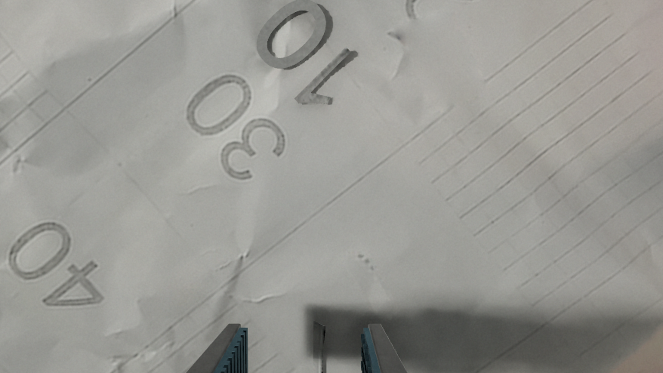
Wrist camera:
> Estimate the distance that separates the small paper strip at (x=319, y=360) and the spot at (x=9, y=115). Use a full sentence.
The 3D distance between the small paper strip at (x=319, y=360) and the spot at (x=9, y=115) comes to 169 mm.
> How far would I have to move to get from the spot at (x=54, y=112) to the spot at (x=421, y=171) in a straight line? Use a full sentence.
The direct distance between the spot at (x=54, y=112) and the spot at (x=421, y=171) works out to 157 mm.
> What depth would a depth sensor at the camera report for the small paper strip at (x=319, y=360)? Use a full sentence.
The small paper strip at (x=319, y=360) has a depth from the camera of 171 mm.
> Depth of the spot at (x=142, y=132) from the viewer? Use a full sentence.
Looking through the camera, the spot at (x=142, y=132) is about 162 mm away.
